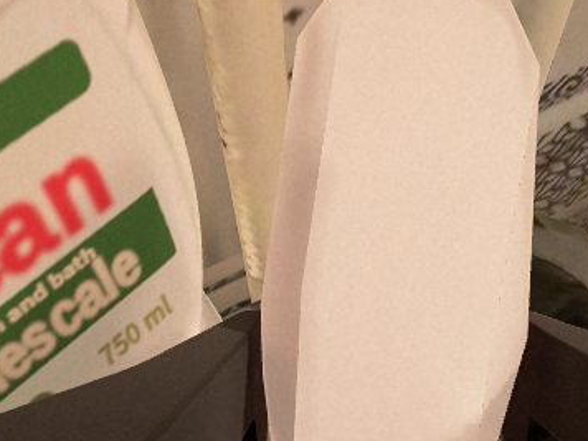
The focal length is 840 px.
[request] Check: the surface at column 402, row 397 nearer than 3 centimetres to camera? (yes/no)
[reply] no
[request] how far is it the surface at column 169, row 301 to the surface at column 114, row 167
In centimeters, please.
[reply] 5.0 centimetres
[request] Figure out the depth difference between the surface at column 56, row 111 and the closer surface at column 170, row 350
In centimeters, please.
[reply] 6.7 centimetres
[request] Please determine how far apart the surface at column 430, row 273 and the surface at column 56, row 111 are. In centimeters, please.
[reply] 8.4 centimetres
